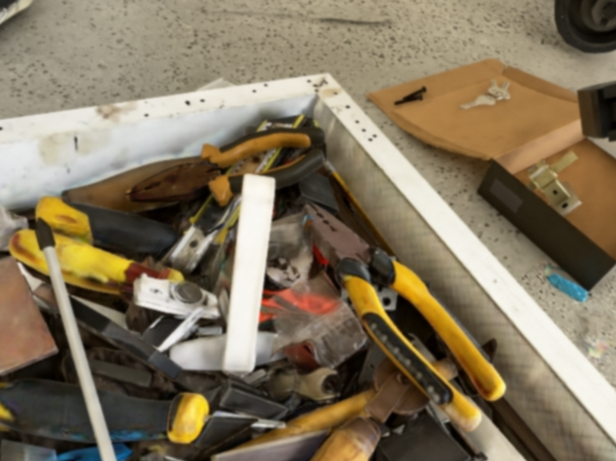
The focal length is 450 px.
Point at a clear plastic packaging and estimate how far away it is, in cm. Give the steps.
Position in the image: (313, 325)
Opposite edges: (272, 342), (344, 301)
Size in pixels = sqrt((344 - 272)^2 + (342 - 301)^2) = 83 px
Actual size ≈ 5.2 cm
Distance from the camera = focal length * actual size / size in pixels = 450 * 5.2 / 83 = 28.2 cm
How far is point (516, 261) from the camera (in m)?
0.406
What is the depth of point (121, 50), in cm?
50.4
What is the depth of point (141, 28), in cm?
53.8
